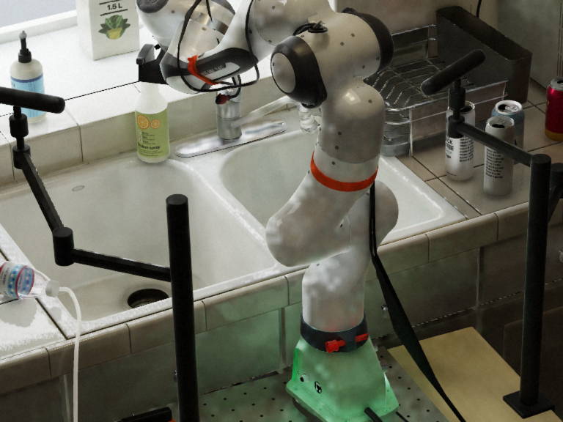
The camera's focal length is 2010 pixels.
How far does the camera sit from the dish rack at (x=408, y=54)? Round it.
4.4 m
From where this photo was taken, how far away is the spray bottle at (x=152, y=127)? Round it.
4.1 m
What depth would a depth sensor at the camera report for the faucet at (x=225, y=113)? Round it.
4.1 m
Estimate the camera's range to the surface at (x=168, y=175). Round it.
4.1 m
From the camera, how far is the surface at (x=488, y=409)? Round it.
3.7 m
How far is the dish rack at (x=408, y=54) located from the faucet at (x=225, y=113)? Round it.
0.5 m
ok so the surface at (x=92, y=379) and the surface at (x=84, y=93), which one is further away from the camera in this shot
the surface at (x=84, y=93)
Does the surface at (x=477, y=130) lie beyond 2 m of the camera?
yes
